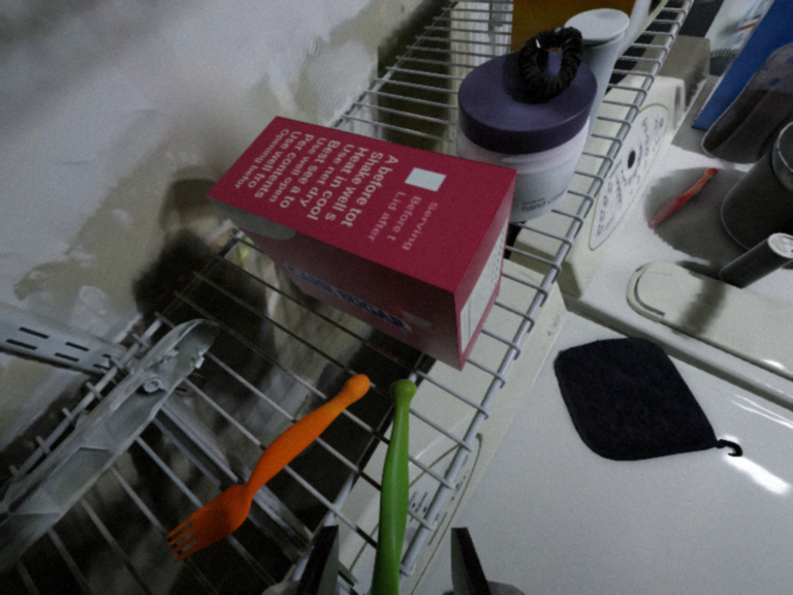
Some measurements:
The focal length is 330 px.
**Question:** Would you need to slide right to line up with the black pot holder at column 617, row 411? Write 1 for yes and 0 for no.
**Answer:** 1

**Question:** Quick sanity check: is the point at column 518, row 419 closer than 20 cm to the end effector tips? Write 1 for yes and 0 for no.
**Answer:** 0

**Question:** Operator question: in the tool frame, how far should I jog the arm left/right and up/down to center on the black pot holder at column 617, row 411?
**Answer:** 31.0 cm right, then 3.2 cm down

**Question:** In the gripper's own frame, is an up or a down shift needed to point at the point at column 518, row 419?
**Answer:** down

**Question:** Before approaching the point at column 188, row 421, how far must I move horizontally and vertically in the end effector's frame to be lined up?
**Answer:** 17.1 cm left, then 1.1 cm up

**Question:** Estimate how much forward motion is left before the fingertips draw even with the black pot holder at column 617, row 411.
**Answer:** 32.0 cm

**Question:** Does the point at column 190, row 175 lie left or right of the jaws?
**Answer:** left

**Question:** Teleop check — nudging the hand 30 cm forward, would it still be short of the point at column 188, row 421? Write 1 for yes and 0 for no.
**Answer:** 0

